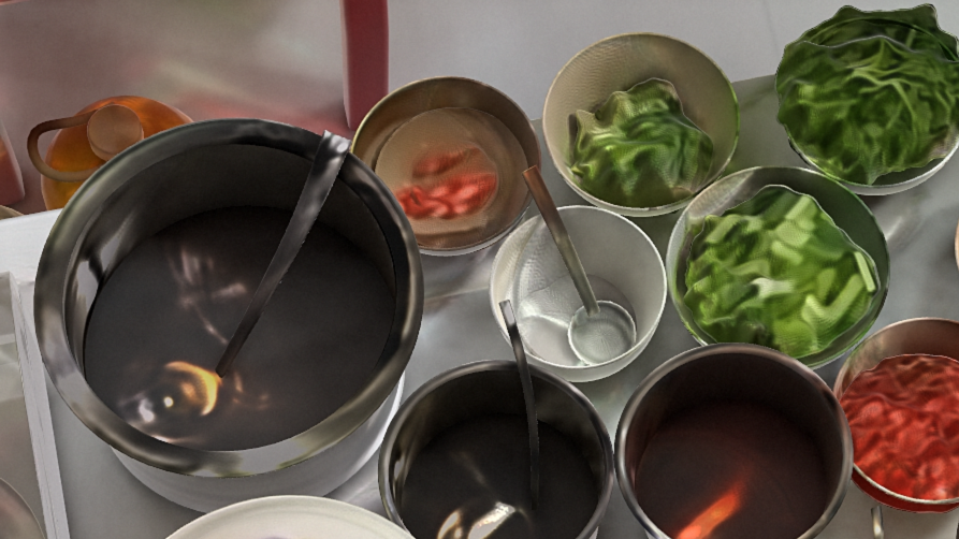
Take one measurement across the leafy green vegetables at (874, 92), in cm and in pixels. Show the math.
Real size ≈ 15.0 cm
Edges: (803, 153), (947, 32)
Size in pixels = √((947 − 803)² + (153 − 32)²) = 188 px
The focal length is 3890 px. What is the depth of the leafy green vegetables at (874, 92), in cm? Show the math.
Depth = focal length × real size / size in pixels = 3890 × 15.0 / 188 = 310.4 cm
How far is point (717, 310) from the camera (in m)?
2.857
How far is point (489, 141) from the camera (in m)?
2.958
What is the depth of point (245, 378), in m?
2.874
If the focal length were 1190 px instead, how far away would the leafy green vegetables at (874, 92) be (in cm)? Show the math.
Depth = focal length × real size / size in pixels = 1190 × 15.0 / 188 = 94.9 cm
